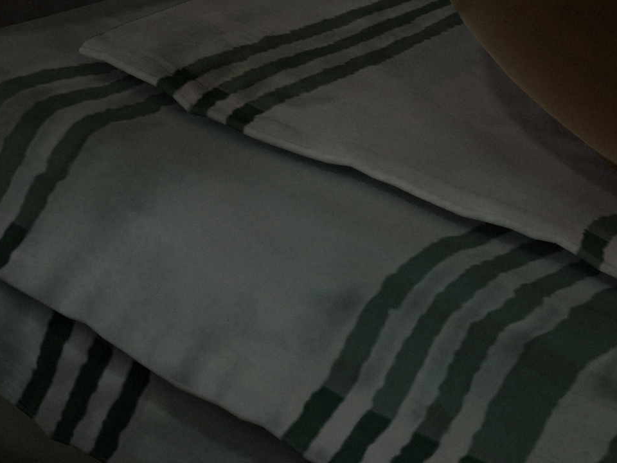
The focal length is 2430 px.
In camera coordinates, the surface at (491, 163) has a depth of 58.0 cm.
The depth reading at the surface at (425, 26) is 68.7 cm.
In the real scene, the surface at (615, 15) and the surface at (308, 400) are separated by 10.8 cm, point to point.
